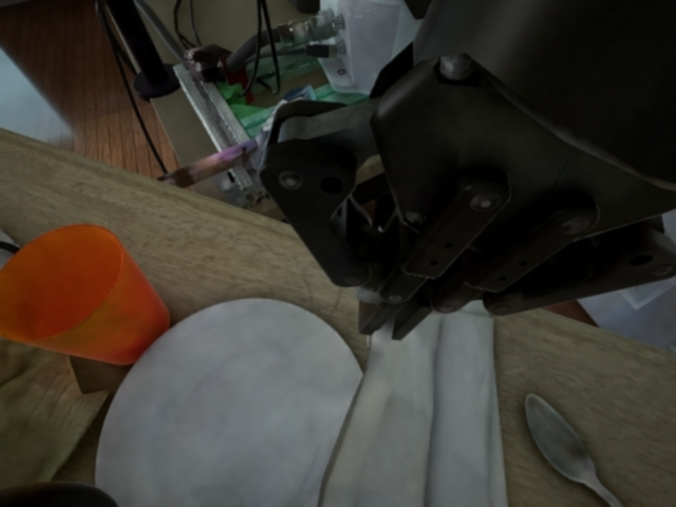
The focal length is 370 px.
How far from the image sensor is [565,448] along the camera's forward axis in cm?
22.8

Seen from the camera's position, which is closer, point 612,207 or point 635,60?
point 635,60

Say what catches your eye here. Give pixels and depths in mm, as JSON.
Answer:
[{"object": "silver spoon", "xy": [554, 445], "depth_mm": 230}, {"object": "orange cup", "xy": [69, 302], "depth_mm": 266}]

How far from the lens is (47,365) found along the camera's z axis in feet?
0.826

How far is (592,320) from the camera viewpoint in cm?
120.3

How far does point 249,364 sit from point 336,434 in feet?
0.255

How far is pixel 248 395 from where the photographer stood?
10.06 inches

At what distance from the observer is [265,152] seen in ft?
0.302

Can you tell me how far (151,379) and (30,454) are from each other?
0.254ft

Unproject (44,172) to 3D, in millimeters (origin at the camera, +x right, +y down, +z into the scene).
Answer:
(-308, -85, 394)

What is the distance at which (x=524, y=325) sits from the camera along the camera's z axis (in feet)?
0.891

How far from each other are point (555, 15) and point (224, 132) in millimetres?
475

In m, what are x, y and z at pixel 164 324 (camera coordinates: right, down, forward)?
(-0.130, 0.053, 0.280)

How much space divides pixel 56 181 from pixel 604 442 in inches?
20.33

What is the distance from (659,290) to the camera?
0.954 meters

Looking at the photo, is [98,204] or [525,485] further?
[98,204]

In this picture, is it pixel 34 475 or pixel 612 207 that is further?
pixel 34 475

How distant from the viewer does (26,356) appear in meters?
0.263
